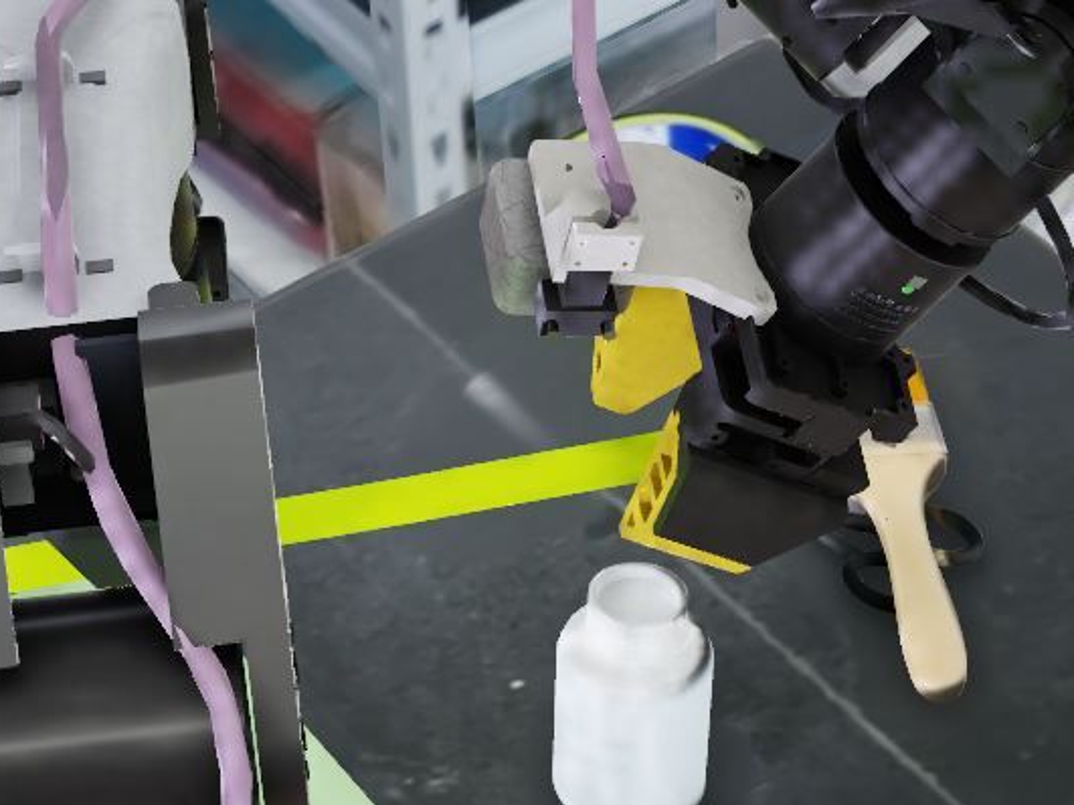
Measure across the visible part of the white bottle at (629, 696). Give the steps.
Real span ≈ 5.0 cm
Opposite edges: (556, 694), (709, 699)
Span in the image = √((709 − 556)² + (699 − 694)²) = 153 px
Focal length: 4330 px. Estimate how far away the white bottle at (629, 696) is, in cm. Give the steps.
Distance from the camera = focal length × real span ÷ span in the image = 4330 × 5.0 ÷ 153 = 141.5 cm
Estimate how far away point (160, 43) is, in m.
1.104
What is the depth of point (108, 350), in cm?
97.7
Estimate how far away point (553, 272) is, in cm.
123.7
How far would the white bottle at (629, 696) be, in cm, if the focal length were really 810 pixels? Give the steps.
Distance from the camera = focal length × real span ÷ span in the image = 810 × 5.0 ÷ 153 = 26.5 cm
